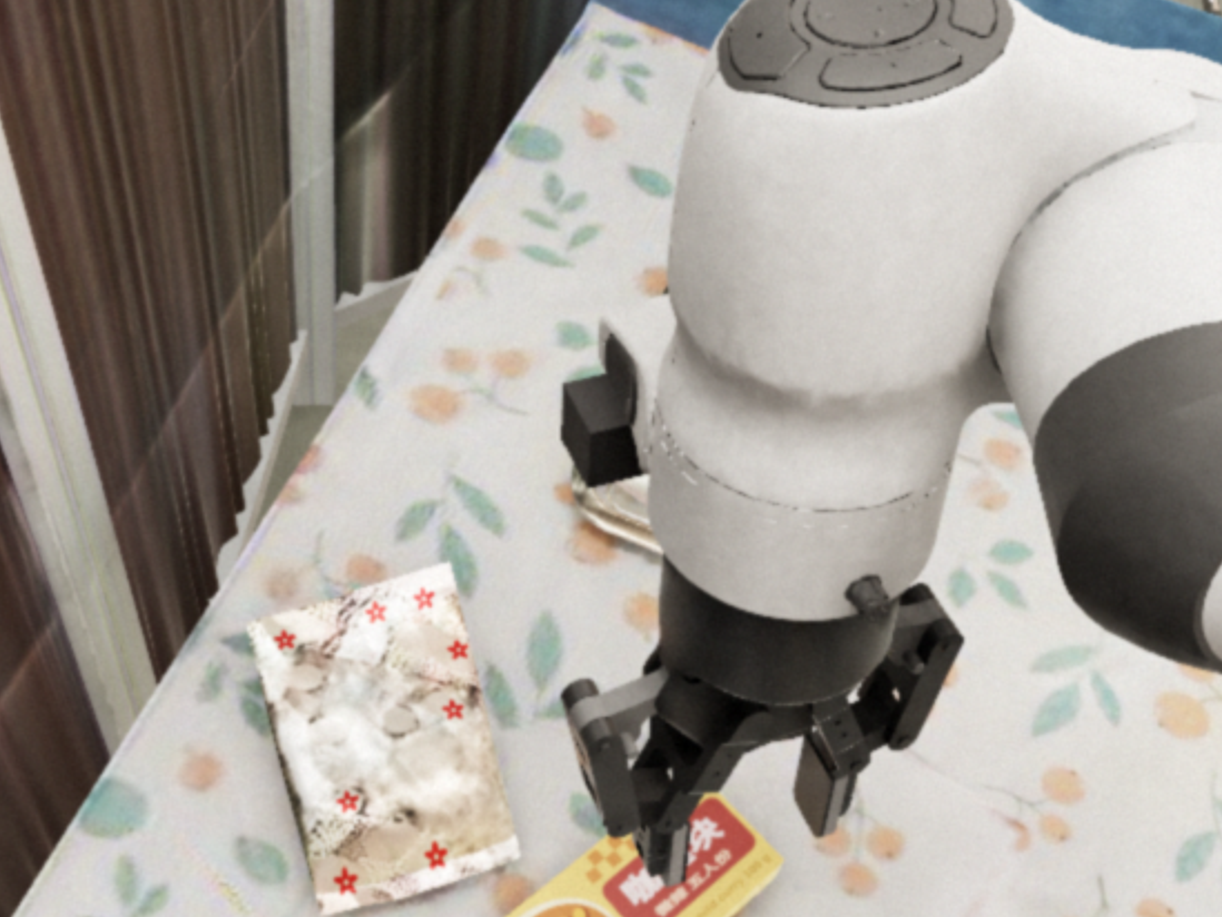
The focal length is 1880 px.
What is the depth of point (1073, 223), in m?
0.470
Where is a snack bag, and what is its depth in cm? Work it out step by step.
Pixel: (381, 740)
Endpoints: (347, 594), (422, 892)
Apparent span = sqrt((422 - 347)^2 + (892 - 594)^2) = 307 px
Real span ≈ 14.7 cm
Distance = focal length * real span / apparent span = 1880 * 14.7 / 307 = 90.0 cm
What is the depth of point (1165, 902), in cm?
91.4
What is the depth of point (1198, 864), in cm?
92.6
